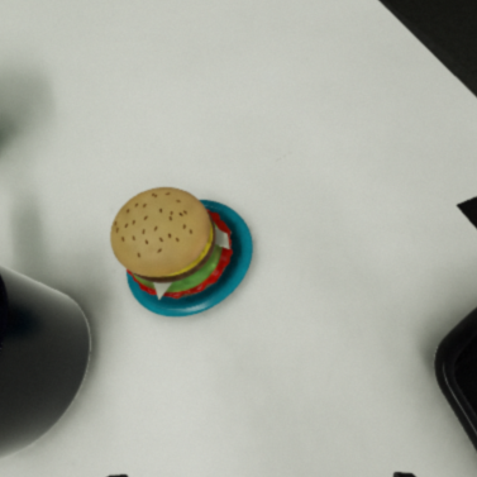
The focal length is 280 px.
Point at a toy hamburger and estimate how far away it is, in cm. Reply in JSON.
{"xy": [165, 239], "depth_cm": 17.3}
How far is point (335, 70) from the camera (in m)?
0.328
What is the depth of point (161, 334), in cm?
21.6
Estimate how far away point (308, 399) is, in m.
0.198
